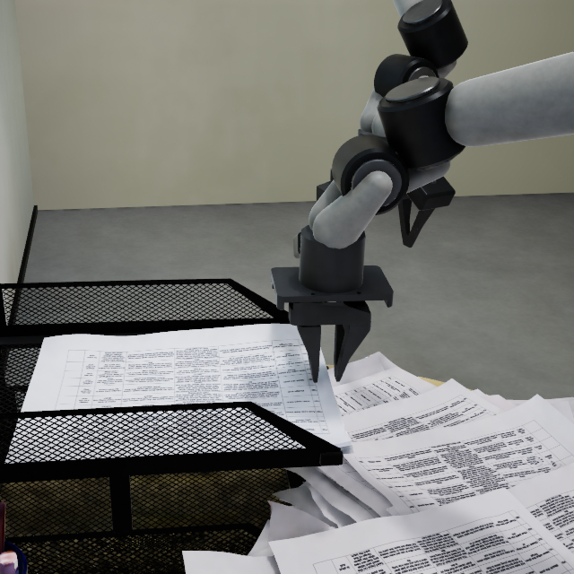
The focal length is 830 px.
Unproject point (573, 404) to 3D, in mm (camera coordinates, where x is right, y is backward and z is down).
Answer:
(351, -1022, 143)

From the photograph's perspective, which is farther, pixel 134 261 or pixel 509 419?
pixel 134 261

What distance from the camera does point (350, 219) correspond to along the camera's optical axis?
685 mm

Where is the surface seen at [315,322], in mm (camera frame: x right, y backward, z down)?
(24, -723, 31)

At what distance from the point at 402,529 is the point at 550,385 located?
4.404ft

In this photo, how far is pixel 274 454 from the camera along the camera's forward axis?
0.68m

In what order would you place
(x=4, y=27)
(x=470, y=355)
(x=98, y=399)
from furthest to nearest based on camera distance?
(x=4, y=27) → (x=470, y=355) → (x=98, y=399)

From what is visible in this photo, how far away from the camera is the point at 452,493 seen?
0.82 meters

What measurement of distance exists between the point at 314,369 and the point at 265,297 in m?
1.62

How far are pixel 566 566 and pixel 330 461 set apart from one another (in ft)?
0.80

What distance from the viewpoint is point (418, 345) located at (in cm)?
213.9

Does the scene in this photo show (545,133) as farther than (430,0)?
No

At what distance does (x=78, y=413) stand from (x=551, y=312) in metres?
1.93

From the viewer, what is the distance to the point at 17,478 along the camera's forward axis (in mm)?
659

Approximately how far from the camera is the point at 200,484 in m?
0.88

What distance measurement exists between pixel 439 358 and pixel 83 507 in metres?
1.39

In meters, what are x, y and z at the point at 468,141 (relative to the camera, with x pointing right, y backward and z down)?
(0.144, -0.663, -0.116)

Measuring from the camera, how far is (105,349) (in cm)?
83.7

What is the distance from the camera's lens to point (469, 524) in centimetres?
76.8

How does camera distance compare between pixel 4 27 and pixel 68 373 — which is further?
pixel 4 27

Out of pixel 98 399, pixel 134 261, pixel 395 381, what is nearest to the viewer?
pixel 98 399

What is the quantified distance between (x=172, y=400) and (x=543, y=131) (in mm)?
392

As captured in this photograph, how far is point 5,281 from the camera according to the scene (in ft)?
6.99
